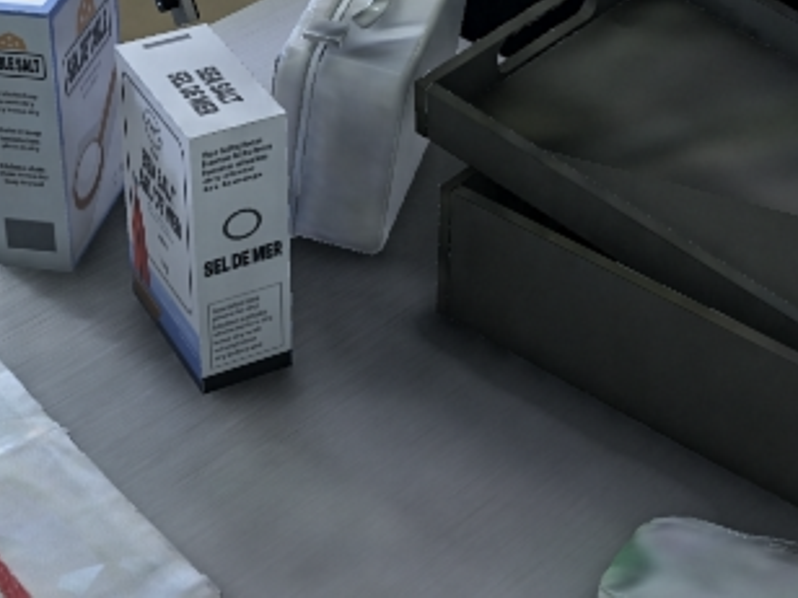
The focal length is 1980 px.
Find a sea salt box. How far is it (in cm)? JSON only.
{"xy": [216, 200], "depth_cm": 96.9}
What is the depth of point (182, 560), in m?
0.927
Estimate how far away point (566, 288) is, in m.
1.010
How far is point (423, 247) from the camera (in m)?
1.141
